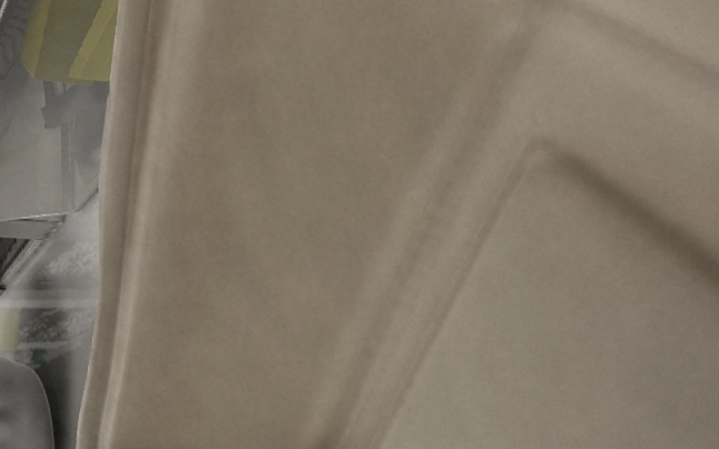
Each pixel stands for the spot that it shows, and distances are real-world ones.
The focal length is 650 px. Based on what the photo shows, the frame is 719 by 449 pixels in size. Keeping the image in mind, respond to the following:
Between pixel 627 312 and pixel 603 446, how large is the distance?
0.053 ft

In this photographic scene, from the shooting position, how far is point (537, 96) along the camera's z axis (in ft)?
0.274

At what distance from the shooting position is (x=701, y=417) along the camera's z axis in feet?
0.227

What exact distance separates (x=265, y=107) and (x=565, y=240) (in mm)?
43

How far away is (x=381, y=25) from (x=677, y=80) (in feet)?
0.113

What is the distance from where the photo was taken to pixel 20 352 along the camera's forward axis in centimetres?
33.8

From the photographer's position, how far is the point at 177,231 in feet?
0.331

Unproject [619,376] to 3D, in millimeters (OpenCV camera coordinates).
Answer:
(28, 17, 76)

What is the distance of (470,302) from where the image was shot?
3.70 inches

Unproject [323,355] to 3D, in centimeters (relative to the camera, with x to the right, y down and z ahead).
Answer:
(-0.7, 2.3, 11.6)

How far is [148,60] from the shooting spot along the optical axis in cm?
8.8

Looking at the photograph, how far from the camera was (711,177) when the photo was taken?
0.067 metres

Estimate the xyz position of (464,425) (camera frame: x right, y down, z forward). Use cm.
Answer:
(1.5, 2.9, 9.7)

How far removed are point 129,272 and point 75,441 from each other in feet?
0.616

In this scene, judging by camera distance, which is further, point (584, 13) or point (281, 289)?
point (281, 289)

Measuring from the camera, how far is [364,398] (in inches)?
4.71

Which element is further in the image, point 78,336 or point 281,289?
point 78,336

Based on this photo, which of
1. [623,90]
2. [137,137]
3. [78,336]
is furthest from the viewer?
[78,336]

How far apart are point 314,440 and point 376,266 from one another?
1.73 inches

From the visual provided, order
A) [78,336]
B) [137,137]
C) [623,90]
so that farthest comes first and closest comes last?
[78,336]
[137,137]
[623,90]

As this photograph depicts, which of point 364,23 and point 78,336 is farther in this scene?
point 78,336

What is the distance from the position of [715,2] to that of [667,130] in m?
0.022

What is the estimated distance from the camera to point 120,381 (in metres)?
0.120
